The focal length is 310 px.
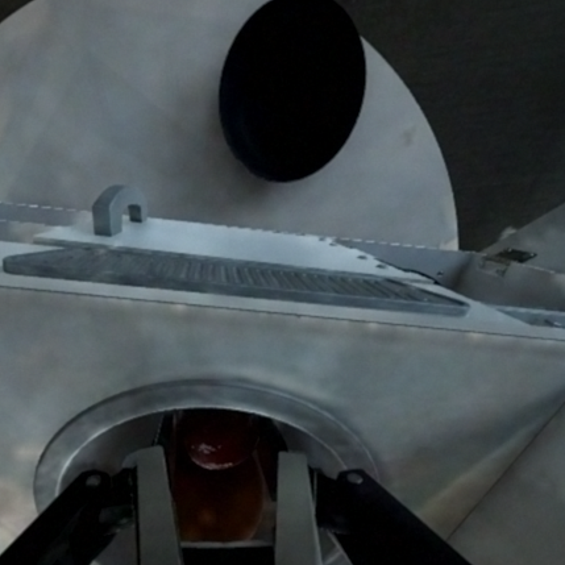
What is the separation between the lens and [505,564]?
12.8cm

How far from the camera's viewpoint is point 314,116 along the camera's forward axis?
1.729ft

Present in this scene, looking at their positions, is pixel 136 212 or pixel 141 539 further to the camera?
pixel 136 212

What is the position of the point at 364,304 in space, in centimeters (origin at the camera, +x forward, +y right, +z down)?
(13.9, 2.9, 1.5)

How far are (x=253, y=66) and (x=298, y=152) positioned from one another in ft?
0.377

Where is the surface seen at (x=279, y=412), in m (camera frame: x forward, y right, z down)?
(0.108, -0.002, 0.052)

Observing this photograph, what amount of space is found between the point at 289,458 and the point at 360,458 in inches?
1.57

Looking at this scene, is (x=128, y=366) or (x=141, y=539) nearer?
(x=141, y=539)

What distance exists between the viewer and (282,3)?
0.440m

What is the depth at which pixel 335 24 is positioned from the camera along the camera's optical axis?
46.8 cm

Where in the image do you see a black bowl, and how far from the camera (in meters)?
(296, 41), 0.493 meters

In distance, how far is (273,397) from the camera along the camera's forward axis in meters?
0.106

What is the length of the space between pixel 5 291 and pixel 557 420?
0.201m

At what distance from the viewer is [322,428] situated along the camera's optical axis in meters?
0.114

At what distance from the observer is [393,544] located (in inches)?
3.26

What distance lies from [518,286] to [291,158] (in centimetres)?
33.4

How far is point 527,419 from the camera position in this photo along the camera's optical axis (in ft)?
0.442

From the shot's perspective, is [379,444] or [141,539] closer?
[141,539]
